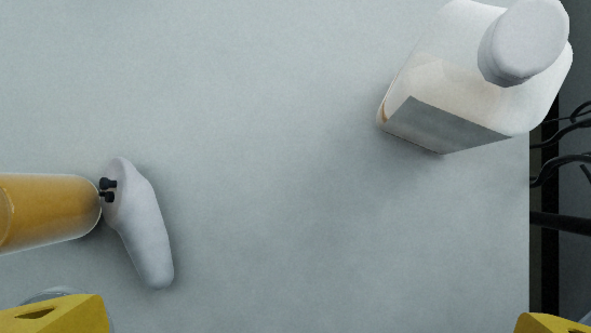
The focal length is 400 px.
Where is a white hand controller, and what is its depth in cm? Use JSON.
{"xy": [149, 243], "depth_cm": 37.0}
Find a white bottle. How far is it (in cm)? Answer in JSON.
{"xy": [455, 65], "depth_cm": 21.5}
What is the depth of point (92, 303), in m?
0.090
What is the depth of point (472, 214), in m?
0.398
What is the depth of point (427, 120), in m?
0.281
